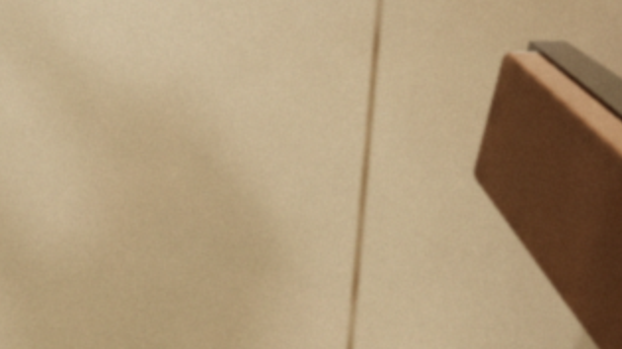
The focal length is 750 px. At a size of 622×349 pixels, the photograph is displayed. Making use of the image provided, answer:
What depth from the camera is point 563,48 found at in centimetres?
8.5

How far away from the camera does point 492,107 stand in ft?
0.29

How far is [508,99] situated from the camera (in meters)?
0.08

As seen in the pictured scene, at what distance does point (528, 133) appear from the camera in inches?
3.14

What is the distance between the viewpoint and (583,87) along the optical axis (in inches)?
3.01
